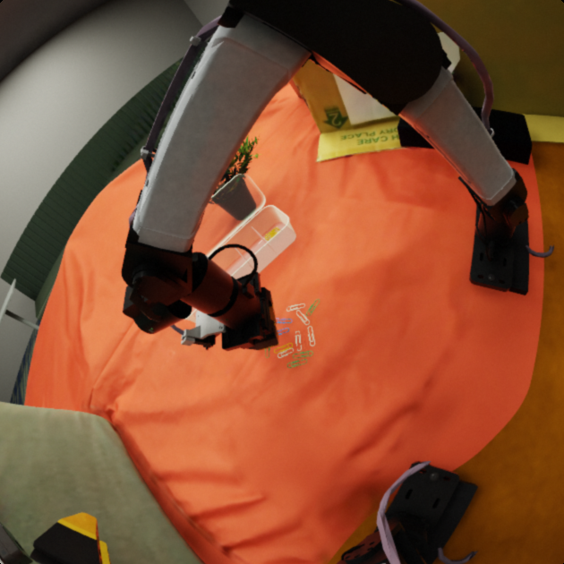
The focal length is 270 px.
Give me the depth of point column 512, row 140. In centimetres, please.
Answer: 35.0 cm
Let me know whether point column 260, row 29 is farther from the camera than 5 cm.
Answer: yep
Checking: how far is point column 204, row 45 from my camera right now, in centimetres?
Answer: 11.7 cm
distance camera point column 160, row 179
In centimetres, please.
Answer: 16.9 cm
